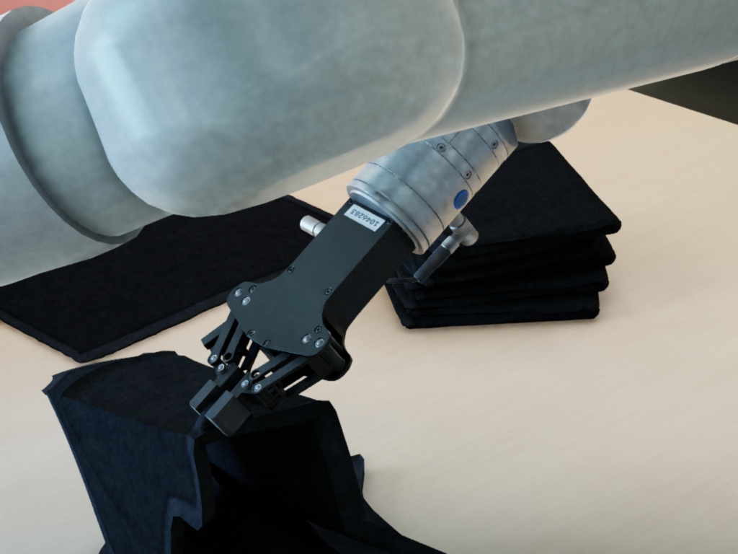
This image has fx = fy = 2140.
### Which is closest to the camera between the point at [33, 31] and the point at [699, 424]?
The point at [33, 31]

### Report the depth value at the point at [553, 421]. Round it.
Approx. 1.5m

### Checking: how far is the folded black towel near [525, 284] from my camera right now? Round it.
Approx. 1.7m

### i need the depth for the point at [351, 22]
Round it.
Approx. 0.7m

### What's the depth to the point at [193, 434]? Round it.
Approx. 1.2m

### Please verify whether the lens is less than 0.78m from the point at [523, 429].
No

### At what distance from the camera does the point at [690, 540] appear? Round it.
Approx. 1.4m

